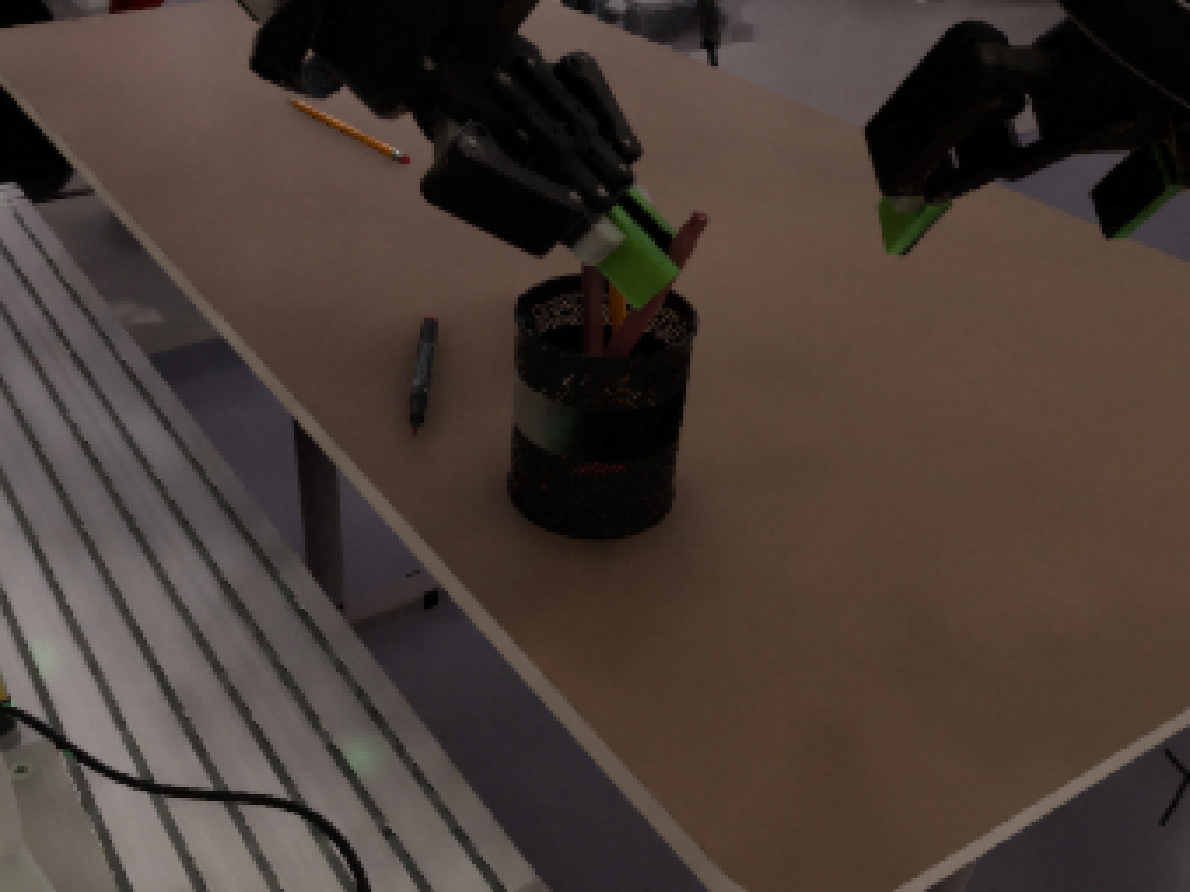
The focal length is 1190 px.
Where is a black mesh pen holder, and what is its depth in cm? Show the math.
Position in the image: (558, 358)
Endpoints: (514, 397), (682, 420)
Size in pixels = √((682 − 514)² + (420 − 397)²) = 170 px
True size ≈ 7.7 cm
Distance from the camera = focal length × true size / size in pixels = 1190 × 7.7 / 170 = 53.9 cm
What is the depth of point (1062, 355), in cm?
70.7
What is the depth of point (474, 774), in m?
1.583
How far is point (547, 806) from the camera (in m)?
1.543
